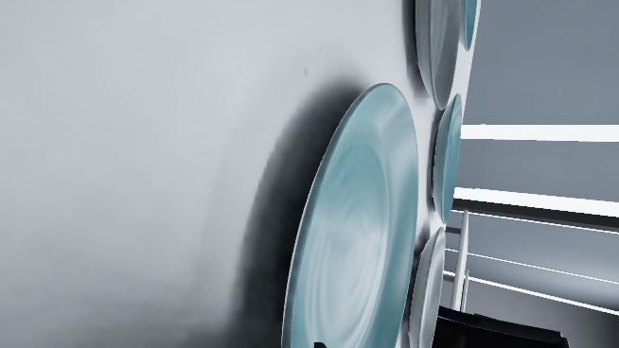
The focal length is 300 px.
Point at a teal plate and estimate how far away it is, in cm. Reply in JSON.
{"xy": [443, 168], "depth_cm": 35.6}
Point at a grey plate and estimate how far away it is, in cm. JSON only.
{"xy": [428, 21], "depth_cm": 20.8}
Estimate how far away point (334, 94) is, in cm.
13.9
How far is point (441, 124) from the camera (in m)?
0.383
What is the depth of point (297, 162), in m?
0.118
